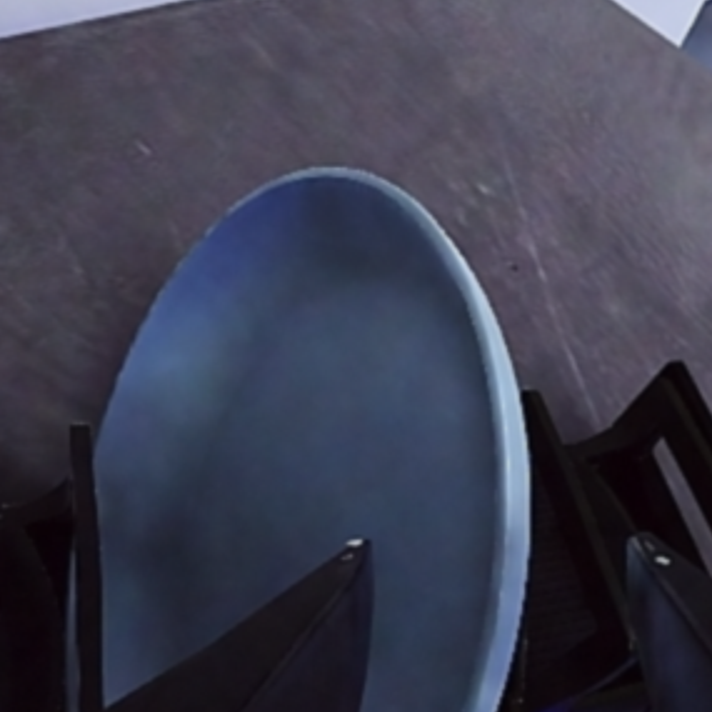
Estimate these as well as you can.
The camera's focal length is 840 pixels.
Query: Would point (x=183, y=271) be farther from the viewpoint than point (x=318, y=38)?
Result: no
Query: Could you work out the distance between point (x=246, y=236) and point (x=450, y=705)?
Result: around 6.1 inches
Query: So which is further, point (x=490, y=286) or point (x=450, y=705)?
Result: point (x=490, y=286)
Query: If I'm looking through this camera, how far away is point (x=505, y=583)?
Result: around 6.0 inches
